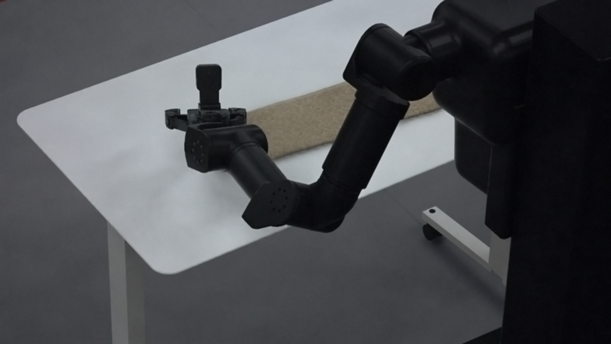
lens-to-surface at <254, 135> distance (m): 3.9
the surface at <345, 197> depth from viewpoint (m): 3.7
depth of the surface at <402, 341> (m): 5.0
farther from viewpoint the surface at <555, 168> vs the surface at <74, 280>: surface at <74, 280>
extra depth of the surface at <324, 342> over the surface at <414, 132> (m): 0.7
